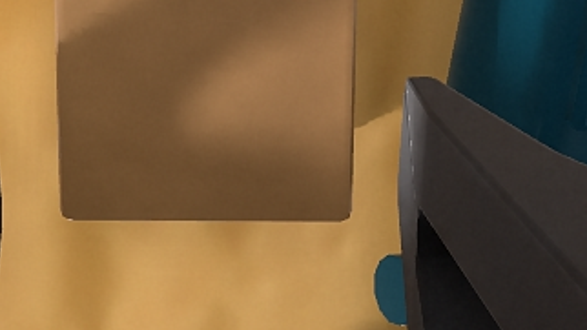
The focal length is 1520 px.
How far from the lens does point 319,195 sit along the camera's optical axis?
0.15 meters

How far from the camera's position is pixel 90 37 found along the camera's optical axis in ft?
0.49

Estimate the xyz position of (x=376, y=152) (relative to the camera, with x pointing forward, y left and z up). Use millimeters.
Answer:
(187, -10, 2)

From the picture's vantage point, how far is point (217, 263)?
0.19m

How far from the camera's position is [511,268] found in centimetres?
10.0

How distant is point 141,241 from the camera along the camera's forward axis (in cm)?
18.9

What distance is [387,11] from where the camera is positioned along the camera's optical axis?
0.18 metres

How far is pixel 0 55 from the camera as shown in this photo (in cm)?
18.2

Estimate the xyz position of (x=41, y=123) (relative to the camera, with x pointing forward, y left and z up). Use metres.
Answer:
(0.184, 0.031, 0.005)

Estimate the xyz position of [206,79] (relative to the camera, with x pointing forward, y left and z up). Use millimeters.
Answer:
(151, 9, 9)

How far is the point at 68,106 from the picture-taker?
15.2cm

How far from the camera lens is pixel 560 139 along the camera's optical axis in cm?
16.2
